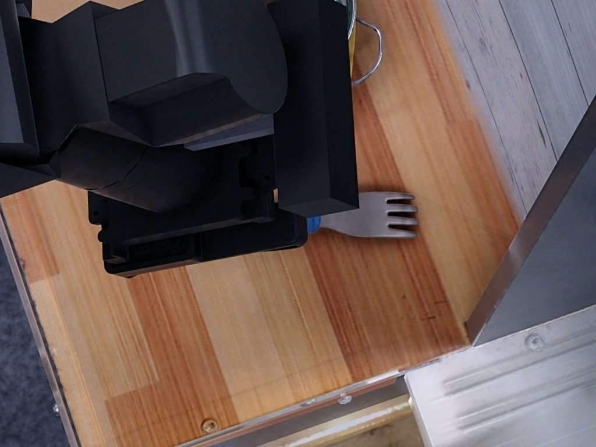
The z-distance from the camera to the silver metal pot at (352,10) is 109 cm.
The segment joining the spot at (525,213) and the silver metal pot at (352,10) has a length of 14 cm.
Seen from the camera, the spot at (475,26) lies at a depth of 108 cm.
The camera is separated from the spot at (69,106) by 84 cm.
